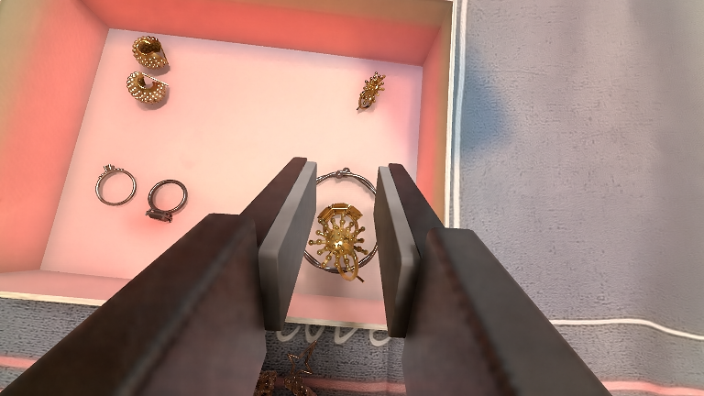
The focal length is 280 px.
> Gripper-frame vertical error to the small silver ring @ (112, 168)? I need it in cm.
down 1.4
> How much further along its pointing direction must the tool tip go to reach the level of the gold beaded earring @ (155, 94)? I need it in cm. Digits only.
8.3
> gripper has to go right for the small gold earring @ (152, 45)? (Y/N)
N
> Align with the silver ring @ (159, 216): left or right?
left
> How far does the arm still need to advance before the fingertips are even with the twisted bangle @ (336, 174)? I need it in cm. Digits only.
6.4
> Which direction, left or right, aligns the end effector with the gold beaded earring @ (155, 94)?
left
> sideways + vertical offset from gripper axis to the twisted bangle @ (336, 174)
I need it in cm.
left 0.7, down 1.8
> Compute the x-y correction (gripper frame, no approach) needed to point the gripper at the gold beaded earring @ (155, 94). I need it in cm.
left 11.0, up 2.3
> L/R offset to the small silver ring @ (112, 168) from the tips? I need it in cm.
left 13.2
